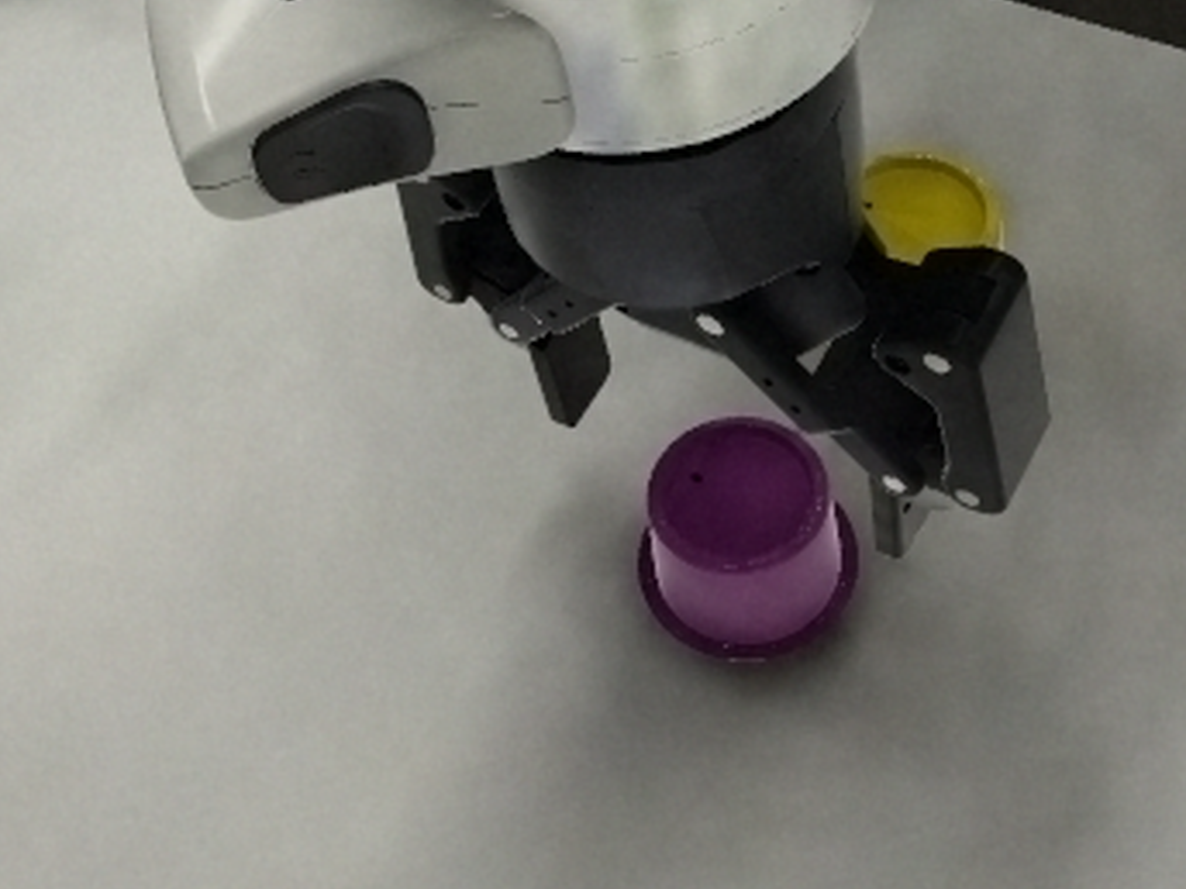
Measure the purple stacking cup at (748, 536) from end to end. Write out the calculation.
True span ≈ 6.4 cm
Edges: (748, 417), (748, 660)
Apparent span = 660 − 417 = 243 px
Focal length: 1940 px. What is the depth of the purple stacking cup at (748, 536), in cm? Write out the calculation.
Depth = focal length × true span / apparent span = 1940 × 6.4 / 243 = 51.1 cm
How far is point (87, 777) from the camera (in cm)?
52.0
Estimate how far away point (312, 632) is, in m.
0.539
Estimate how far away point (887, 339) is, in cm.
38.2
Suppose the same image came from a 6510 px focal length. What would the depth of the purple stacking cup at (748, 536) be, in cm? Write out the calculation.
Depth = focal length × true span / apparent span = 6510 × 6.4 / 243 = 171.5 cm
